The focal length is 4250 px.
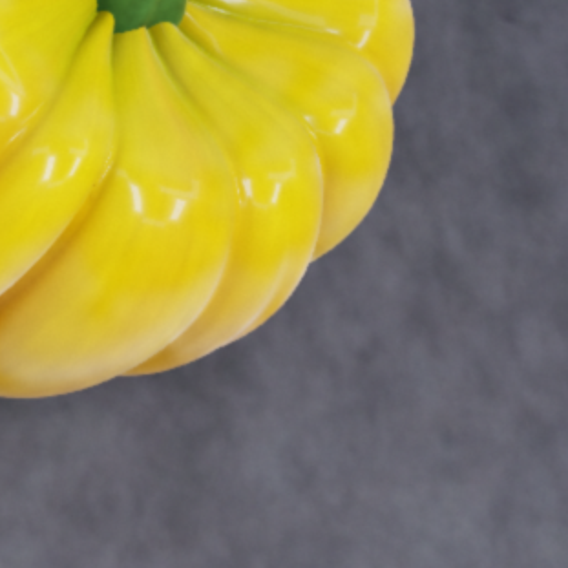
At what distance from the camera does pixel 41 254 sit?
435 mm

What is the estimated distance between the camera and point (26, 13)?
0.434 metres

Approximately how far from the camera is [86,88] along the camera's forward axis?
435mm

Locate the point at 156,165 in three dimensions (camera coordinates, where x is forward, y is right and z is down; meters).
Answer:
(0.435, -0.013, -0.012)

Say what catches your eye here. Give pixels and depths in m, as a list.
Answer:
- yellow pumpkin (46, 55): 0.434 m

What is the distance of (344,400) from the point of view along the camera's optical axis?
50.7cm

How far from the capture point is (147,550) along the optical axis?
0.486 meters

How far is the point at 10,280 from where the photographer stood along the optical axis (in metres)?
0.436

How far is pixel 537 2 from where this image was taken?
1.775 feet

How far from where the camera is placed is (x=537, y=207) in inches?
20.93
